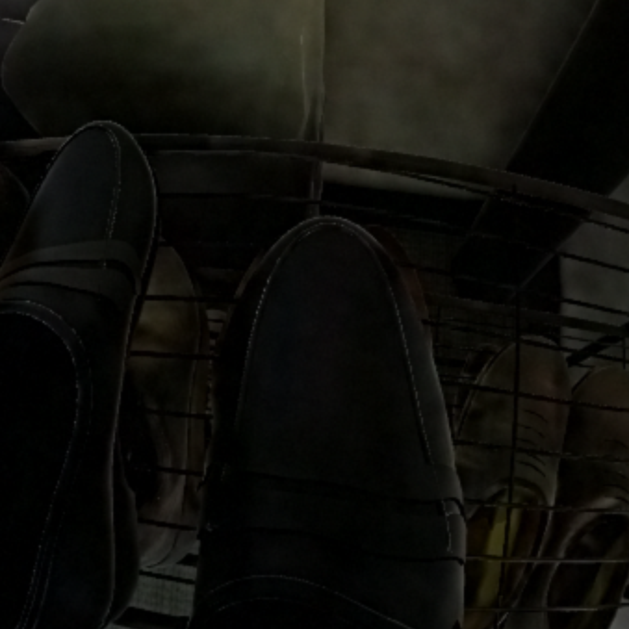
Query: Is the dark shoe seen at (x=58, y=299) or the point at (x=51, y=516) the nearer one?
Result: the point at (x=51, y=516)
Query: camera to the point at (x=39, y=583) distance pls
Use millimeters.
Result: around 151 millimeters
Query: how far away is the point at (x=334, y=390) from the camera in this shot
Use millimeters.
Result: around 174 millimeters
